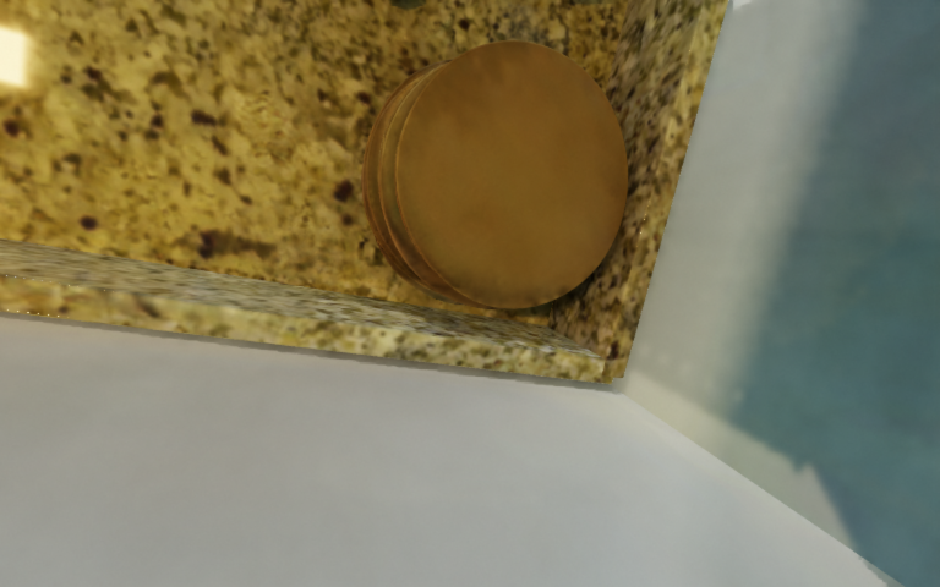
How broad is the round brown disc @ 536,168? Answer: In reality, the round brown disc @ 536,168 is 17.5 cm wide.
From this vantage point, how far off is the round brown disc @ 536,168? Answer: The depth at the round brown disc @ 536,168 is 29.7 cm.
